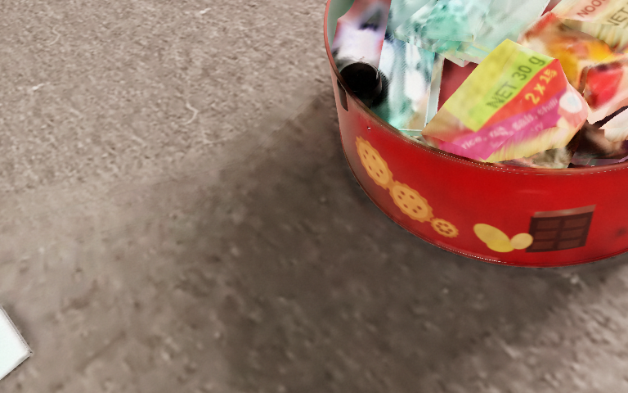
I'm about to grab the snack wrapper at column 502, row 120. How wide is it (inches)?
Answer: 2.2 inches.
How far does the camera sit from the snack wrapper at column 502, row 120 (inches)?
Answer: 10.6 inches.
